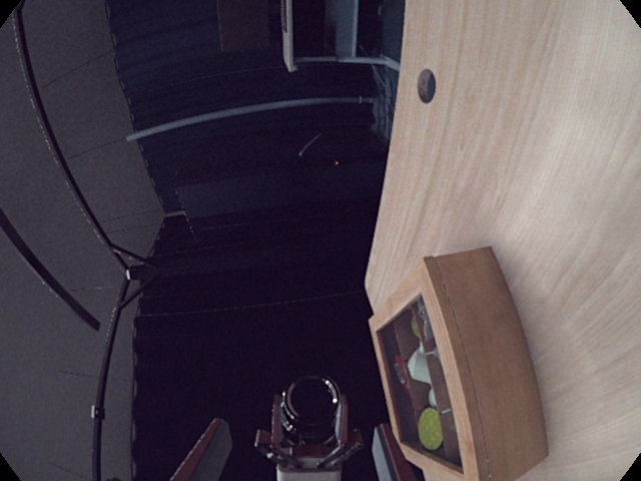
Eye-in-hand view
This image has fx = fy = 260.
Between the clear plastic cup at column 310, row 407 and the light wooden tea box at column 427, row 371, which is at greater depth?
The light wooden tea box
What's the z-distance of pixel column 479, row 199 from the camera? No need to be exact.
24 cm
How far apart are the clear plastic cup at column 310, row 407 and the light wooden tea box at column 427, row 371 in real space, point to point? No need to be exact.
13 cm
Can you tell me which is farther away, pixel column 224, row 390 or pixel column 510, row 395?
Pixel column 224, row 390
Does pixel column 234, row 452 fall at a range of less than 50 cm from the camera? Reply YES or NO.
NO
